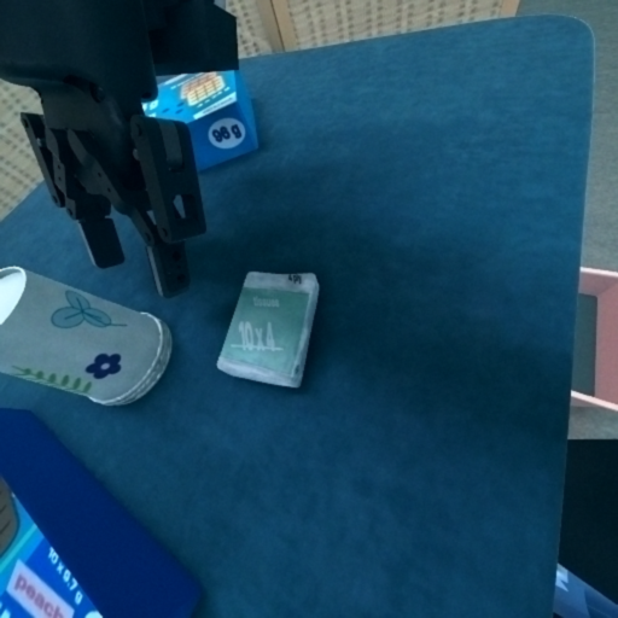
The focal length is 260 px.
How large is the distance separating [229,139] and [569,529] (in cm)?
58.7

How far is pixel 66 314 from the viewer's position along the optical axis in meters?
0.15

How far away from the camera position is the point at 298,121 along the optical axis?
0.31 metres

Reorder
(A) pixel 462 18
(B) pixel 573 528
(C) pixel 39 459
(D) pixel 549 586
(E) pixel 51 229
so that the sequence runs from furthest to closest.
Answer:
(A) pixel 462 18, (E) pixel 51 229, (B) pixel 573 528, (C) pixel 39 459, (D) pixel 549 586

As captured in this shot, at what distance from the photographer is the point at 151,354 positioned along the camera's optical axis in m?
0.19

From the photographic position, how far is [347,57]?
0.35 m

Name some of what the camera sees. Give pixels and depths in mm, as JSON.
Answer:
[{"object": "white paper cup", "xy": [143, 392], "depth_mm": 197}]

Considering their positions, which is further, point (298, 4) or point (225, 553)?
point (298, 4)

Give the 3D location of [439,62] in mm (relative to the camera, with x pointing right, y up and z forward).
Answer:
(148, 279, 293)

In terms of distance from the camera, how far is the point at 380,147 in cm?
25.5

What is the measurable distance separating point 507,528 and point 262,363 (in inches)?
5.60

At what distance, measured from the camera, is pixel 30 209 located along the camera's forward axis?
1.307 ft

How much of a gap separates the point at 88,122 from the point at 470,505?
0.28m

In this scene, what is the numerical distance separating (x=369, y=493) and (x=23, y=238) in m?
0.52

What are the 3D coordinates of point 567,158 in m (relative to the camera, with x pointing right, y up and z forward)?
(0.195, 0.113, 0.195)

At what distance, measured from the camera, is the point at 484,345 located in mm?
154

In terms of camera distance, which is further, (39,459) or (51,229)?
(51,229)

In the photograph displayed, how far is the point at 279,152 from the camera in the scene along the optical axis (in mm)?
296
